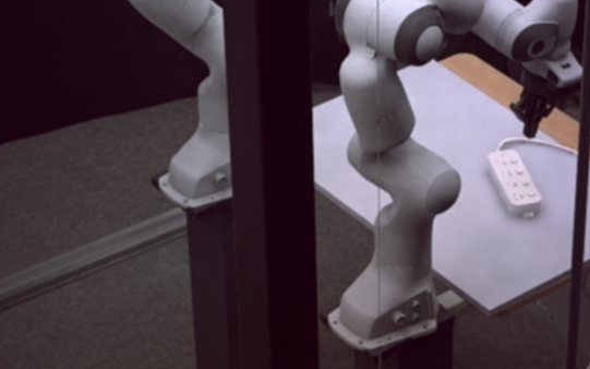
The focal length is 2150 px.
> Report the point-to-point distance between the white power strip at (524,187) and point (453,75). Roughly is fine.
0.5 m.
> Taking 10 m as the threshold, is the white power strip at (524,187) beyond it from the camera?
No.
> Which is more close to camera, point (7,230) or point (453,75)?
Point (453,75).
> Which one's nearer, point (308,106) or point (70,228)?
Point (308,106).
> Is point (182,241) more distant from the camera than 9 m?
No.
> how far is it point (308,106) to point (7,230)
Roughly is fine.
3.1 m.
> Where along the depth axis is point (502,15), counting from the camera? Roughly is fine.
4.1 m.
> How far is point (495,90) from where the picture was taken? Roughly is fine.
4.9 m.
